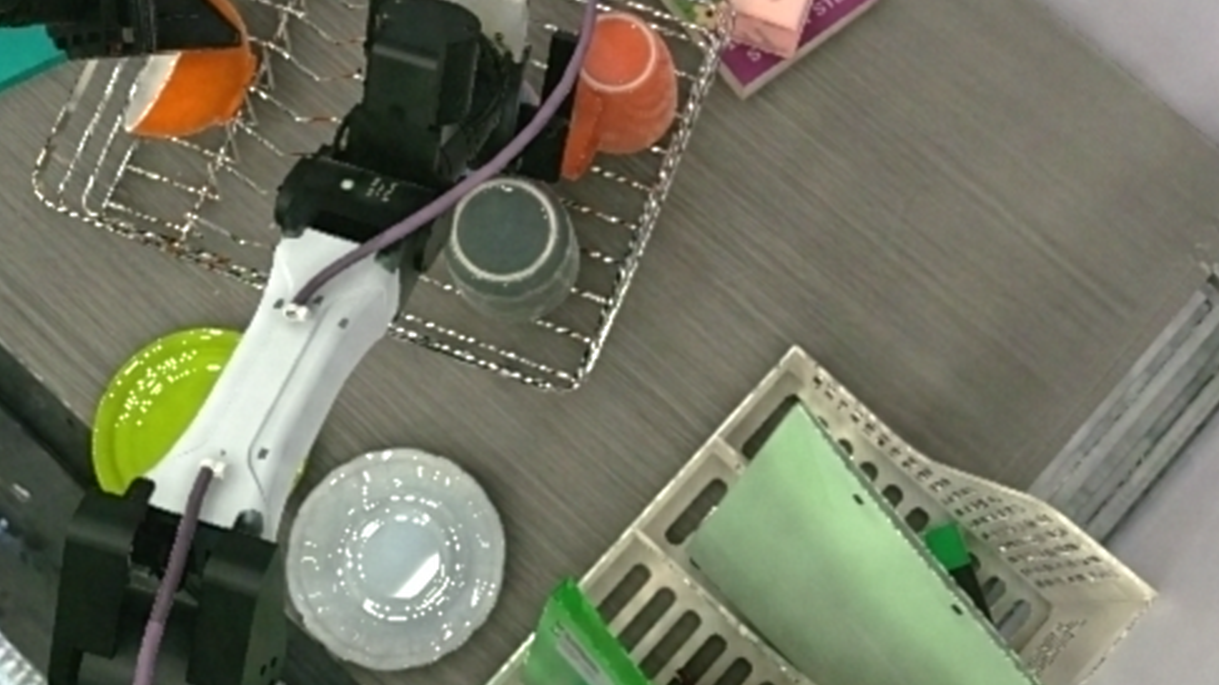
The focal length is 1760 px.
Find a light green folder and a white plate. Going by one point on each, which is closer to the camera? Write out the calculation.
Light green folder: pixel (909, 618), depth ≈ 101.1 cm
White plate: pixel (407, 568), depth ≈ 122.9 cm
Compare the depths: 101.1 < 122.9
Answer: light green folder
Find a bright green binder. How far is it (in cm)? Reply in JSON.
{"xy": [558, 676], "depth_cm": 106.9}
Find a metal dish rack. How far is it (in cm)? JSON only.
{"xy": [43, 166], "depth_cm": 118.4}
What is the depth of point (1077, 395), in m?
1.275
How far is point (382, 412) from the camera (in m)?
1.259
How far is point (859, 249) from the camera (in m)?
1.296
